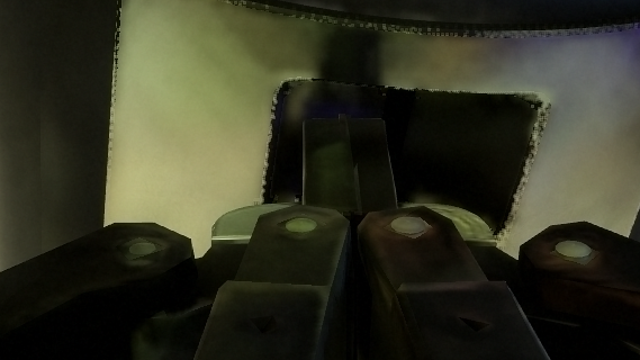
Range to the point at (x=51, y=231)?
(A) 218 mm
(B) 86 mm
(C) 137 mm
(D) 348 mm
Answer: A
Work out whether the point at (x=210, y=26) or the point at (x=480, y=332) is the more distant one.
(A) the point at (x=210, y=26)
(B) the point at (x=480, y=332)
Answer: A
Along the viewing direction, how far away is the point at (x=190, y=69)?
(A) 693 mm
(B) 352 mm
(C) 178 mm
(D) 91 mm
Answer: C
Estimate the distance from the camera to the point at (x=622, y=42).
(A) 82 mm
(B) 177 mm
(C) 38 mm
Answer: B
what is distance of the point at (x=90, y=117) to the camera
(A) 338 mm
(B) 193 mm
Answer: B
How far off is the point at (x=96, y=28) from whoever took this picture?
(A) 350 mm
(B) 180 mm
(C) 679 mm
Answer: B
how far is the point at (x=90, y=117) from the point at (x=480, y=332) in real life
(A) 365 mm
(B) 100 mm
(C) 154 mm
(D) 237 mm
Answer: B
